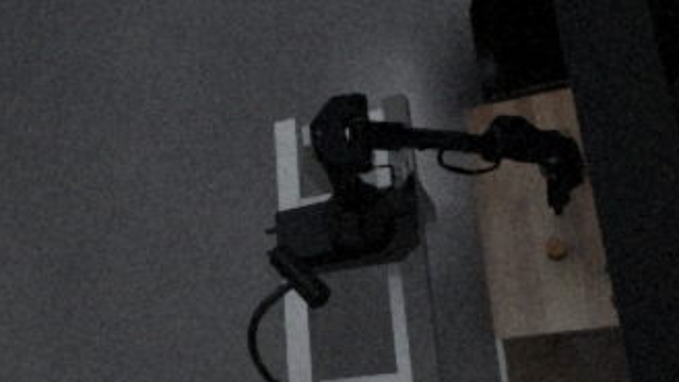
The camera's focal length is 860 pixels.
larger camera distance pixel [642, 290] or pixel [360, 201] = Pixel [360, 201].
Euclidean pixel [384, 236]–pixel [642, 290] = 20.6 inches.
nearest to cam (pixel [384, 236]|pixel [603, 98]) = Pixel [603, 98].
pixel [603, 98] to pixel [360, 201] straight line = 16.7 inches.
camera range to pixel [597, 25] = 41.4 inches.
